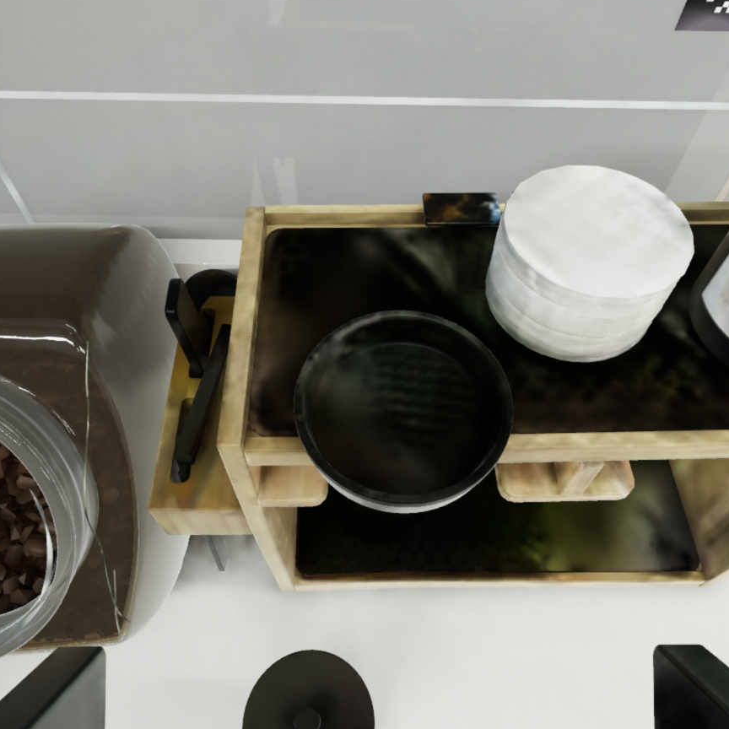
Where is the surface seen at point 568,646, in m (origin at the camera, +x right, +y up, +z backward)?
(0.114, -0.158, -0.361)

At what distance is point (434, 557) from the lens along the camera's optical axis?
1.217ft

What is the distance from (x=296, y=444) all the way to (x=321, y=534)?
0.593 ft

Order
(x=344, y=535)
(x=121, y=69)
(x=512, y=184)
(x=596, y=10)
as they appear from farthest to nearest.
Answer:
1. (x=344, y=535)
2. (x=512, y=184)
3. (x=121, y=69)
4. (x=596, y=10)

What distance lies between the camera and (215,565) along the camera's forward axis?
383 millimetres

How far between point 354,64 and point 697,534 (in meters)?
0.325

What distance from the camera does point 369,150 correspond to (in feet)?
1.073

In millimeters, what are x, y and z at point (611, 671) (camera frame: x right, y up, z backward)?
(136, -168, -354)

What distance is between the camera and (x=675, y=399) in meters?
0.222

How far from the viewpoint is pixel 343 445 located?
0.207 metres

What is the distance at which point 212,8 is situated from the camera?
0.265 meters

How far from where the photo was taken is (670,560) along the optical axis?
14.68 inches

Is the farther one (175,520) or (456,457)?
(175,520)

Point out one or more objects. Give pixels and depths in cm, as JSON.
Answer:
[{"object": "dark glossy clip", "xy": [462, 208], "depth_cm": 26.1}, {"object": "round black container", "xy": [427, 391], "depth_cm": 21.8}, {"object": "black kitchen utensil", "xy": [196, 415], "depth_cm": 27.3}]

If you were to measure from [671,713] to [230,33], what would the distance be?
28.8cm

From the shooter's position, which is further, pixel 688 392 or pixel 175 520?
pixel 175 520

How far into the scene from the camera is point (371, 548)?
373 mm

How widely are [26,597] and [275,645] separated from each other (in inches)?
5.36
